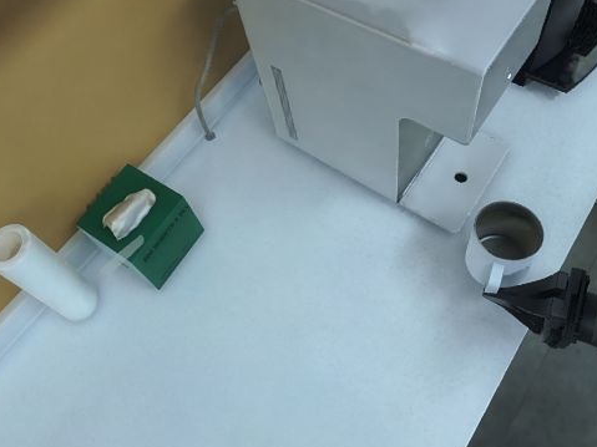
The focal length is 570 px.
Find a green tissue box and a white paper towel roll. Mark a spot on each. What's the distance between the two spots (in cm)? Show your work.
Green tissue box: pixel (126, 219), depth ≈ 78.1 cm
White paper towel roll: pixel (59, 283), depth ≈ 76.9 cm
Difference across the image ≈ 12.0 cm
Depth difference = 78.1 - 76.9 = 1.2 cm
Straight-line distance = √(difference across the image² + depth difference²) = √(12.0² + 1.2²) = 12.1 cm
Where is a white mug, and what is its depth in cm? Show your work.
Pixel: (505, 254)
Opposite edges: (491, 292), (516, 203)
Apparent size = √((516 - 491)² + (292 - 203)²) = 92 px
Real size ≈ 12.0 cm
Depth = focal length · real size / apparent size = 570 · 12.0 / 92 = 74.3 cm
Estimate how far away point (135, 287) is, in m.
0.881
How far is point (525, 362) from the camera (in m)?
1.543
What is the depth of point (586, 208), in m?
0.859
